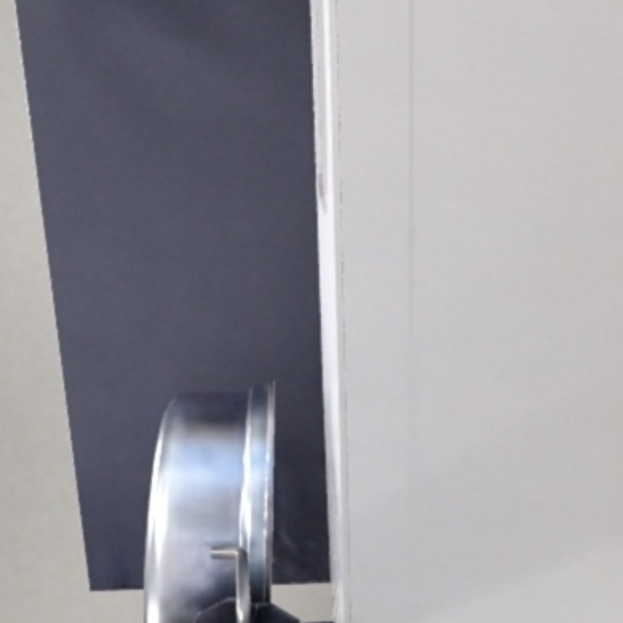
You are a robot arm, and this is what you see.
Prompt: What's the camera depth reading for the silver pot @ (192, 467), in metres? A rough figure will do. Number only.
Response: 0.19

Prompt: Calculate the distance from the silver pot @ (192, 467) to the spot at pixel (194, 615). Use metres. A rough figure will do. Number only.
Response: 0.03

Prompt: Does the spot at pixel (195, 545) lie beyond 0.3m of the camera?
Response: nope

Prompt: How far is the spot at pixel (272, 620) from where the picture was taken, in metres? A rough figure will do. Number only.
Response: 0.16

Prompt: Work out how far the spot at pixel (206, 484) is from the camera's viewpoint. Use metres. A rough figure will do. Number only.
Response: 0.19

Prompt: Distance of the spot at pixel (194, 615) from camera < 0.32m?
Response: yep

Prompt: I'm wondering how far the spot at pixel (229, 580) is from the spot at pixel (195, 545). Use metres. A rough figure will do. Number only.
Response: 0.01

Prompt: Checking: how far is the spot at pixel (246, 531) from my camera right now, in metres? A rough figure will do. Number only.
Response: 0.18

